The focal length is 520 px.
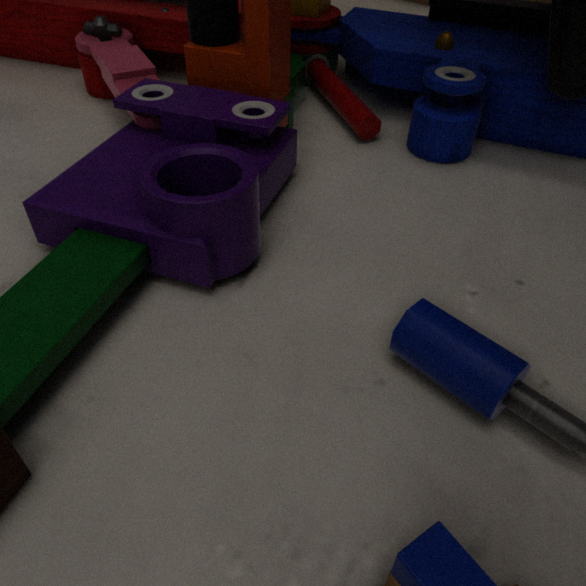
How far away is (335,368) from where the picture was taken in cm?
13.9

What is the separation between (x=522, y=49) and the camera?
23.1 cm

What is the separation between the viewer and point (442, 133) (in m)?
0.211

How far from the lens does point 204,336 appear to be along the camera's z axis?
146 millimetres

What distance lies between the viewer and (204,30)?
0.198m

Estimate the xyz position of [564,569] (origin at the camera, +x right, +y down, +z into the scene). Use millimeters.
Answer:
(53, 54, 103)

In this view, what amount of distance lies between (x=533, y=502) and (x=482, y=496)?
11mm

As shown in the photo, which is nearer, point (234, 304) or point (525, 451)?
point (525, 451)

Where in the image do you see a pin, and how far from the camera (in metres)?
(454,363), 0.124 metres

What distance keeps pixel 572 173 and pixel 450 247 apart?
3.17 inches

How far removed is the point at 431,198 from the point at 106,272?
0.123m

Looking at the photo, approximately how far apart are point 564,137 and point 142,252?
0.599 feet

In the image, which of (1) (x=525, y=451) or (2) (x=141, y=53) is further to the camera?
(2) (x=141, y=53)

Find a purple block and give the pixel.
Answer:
(187, 222)

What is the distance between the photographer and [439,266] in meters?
0.171

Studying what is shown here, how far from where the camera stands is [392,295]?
16.0 centimetres

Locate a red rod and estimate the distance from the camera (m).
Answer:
(352, 111), 0.232 m

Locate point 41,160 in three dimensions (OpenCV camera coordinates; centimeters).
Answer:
(-10.4, -5.5, 21.6)

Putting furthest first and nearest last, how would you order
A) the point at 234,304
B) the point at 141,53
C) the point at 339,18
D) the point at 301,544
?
the point at 339,18 → the point at 141,53 → the point at 234,304 → the point at 301,544

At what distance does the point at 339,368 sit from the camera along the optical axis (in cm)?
13.9
